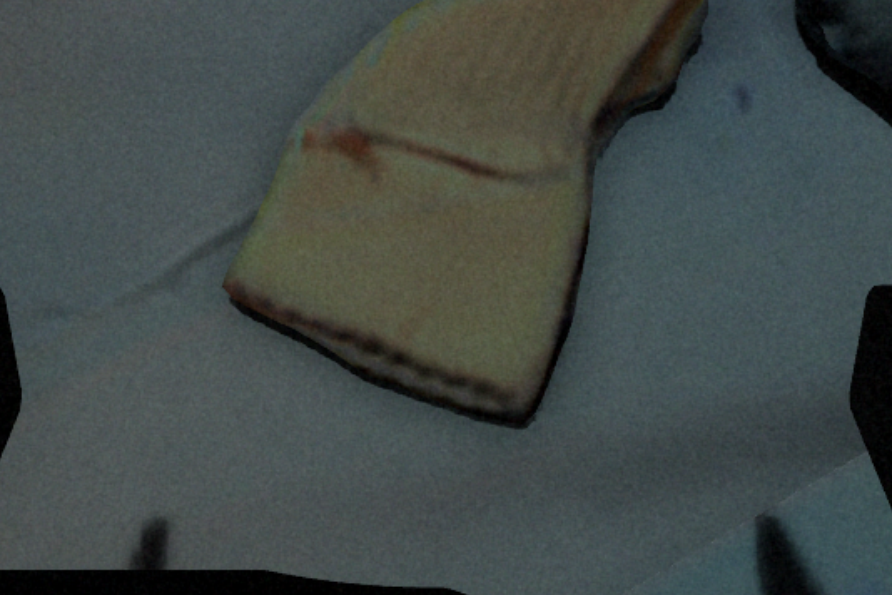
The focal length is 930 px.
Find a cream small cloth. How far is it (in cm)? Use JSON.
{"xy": [440, 152], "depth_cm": 16.7}
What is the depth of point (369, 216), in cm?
16.2
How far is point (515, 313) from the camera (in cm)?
15.7
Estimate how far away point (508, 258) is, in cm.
16.1
